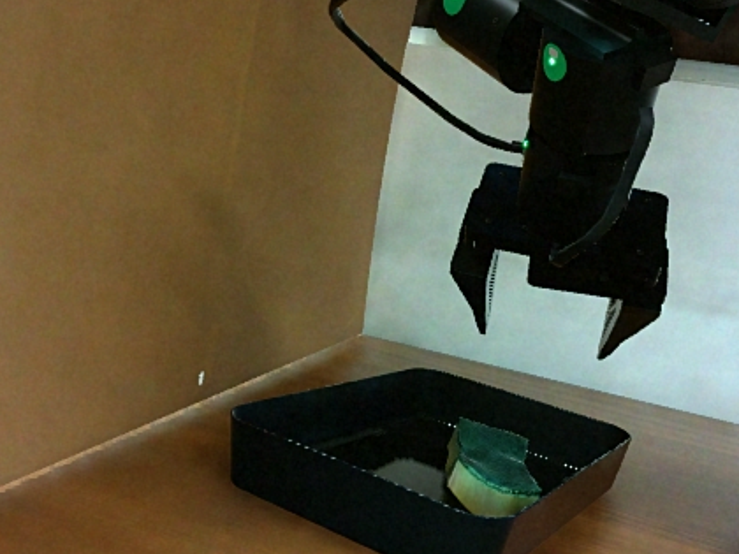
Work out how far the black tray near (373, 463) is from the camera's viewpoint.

I'd estimate 57.9 cm.

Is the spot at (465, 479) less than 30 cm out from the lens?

Nope.

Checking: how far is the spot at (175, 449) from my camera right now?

Roughly 54.6 cm from the viewpoint.

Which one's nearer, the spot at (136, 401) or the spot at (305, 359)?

The spot at (136, 401) is closer.

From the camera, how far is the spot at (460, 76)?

98.5 cm or so.

